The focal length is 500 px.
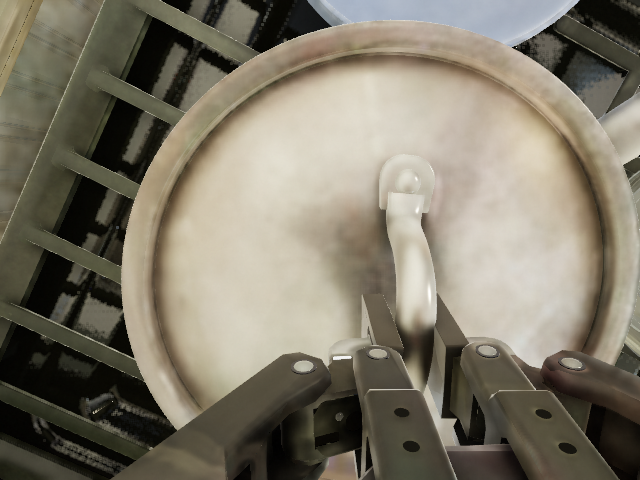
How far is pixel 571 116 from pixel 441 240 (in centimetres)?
6.3

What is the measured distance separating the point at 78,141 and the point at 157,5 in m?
0.092

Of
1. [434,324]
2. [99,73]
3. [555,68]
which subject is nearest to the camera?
[434,324]

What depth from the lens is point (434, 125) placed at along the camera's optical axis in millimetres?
176

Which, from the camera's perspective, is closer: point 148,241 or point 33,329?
point 148,241

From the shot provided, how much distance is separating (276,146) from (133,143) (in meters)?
0.197

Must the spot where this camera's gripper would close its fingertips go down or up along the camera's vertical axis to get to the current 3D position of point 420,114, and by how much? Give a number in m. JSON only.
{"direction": "up", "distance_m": 0.072}

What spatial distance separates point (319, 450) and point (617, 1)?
0.369 metres

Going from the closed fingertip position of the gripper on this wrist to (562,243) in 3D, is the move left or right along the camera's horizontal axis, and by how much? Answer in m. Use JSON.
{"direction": "right", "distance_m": 0.065}

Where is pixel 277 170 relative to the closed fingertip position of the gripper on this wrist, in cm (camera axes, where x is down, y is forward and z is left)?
(-5.2, 0.8, 4.1)

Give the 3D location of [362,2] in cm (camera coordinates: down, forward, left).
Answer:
(-13.5, 28.8, -2.4)

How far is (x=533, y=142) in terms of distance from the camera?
183 millimetres

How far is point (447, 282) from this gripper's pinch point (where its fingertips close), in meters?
0.027

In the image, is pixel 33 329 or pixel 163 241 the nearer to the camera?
pixel 163 241

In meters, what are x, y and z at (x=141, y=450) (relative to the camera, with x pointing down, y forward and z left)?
(0.135, 0.325, 0.115)

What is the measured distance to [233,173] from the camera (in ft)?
0.587

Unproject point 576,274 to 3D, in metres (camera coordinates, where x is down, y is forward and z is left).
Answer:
(0.013, 0.196, -0.099)

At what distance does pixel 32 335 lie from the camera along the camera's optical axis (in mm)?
351

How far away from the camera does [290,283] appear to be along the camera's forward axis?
0.180 metres

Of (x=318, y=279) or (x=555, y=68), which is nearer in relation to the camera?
(x=318, y=279)

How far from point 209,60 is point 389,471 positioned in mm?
316

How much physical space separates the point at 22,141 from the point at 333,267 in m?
0.379

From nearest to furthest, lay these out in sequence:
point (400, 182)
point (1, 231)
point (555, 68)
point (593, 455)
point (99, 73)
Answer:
point (593, 455) < point (400, 182) < point (99, 73) < point (555, 68) < point (1, 231)

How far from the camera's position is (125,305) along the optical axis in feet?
0.610

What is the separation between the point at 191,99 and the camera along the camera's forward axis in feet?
1.120

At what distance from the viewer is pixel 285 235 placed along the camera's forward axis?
0.582 feet

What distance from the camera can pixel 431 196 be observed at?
0.570 feet
